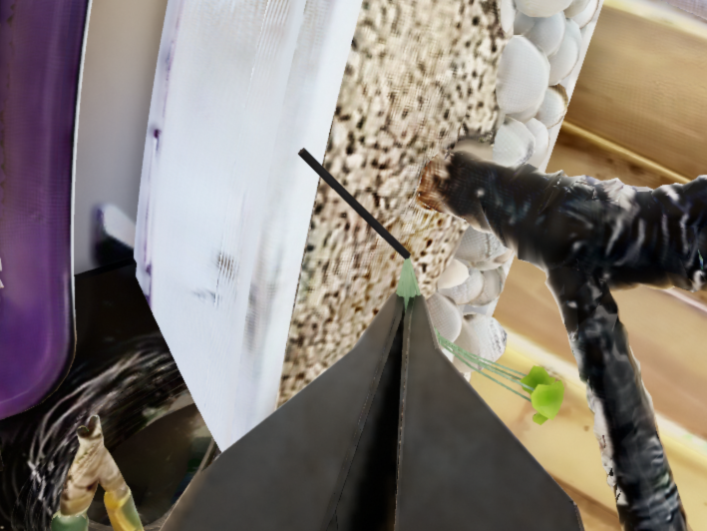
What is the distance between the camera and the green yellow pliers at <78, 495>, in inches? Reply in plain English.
Depth: 9 inches.
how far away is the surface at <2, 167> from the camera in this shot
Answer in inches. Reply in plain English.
Roughly 7 inches.
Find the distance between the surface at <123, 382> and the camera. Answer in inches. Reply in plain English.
11 inches from the camera.
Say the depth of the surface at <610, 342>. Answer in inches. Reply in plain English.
Approximately 5 inches.
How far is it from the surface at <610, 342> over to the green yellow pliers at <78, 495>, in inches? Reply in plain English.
Around 9 inches.
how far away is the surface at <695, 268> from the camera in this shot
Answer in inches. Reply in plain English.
Its depth is about 5 inches.
